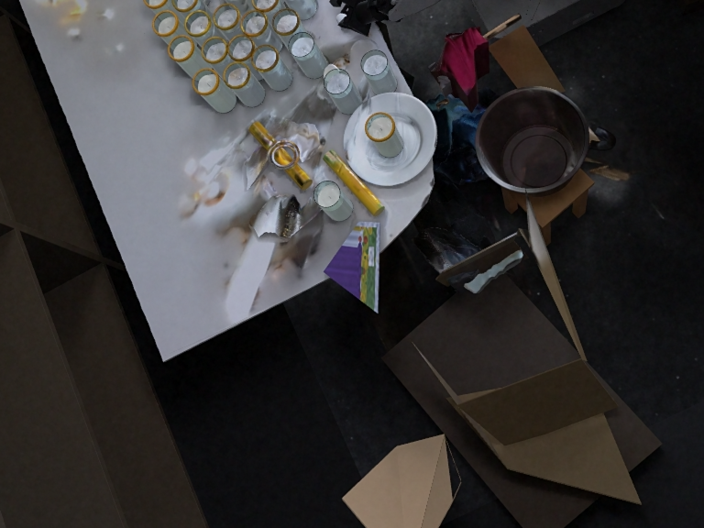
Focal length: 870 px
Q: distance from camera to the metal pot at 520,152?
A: 2.60 metres
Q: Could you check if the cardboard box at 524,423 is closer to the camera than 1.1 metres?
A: no
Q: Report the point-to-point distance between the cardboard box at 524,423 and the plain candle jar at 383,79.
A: 1.05 metres
